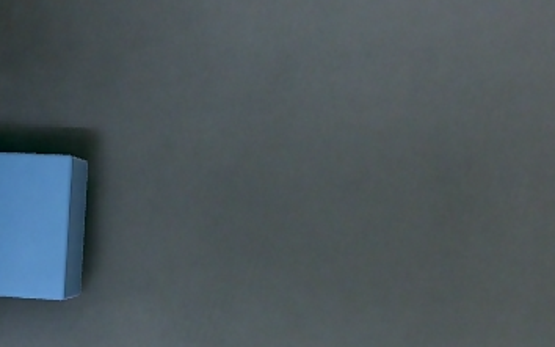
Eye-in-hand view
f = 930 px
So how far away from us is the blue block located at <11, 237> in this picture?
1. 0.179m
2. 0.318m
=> 1
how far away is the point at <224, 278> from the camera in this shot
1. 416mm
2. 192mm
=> 2
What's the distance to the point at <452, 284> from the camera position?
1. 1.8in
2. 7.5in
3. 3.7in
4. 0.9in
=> 2
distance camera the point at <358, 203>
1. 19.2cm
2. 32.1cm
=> 1
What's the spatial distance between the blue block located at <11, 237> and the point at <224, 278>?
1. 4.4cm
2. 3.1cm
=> 1
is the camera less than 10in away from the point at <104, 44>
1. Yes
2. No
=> 1
